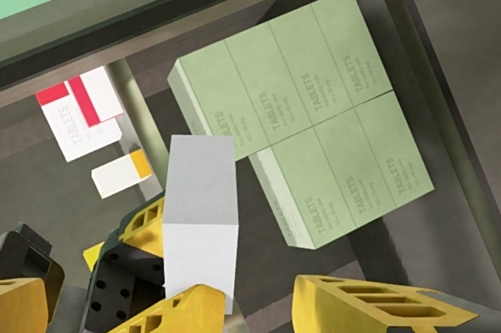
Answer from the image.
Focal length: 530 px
the small rectangular box near (192,161) L-R distance from jaws (centimeters)	right by 0.6
forward gap from the gripper tips along the tool axis to the small rectangular box near (192,161) (centimeters)	10.5
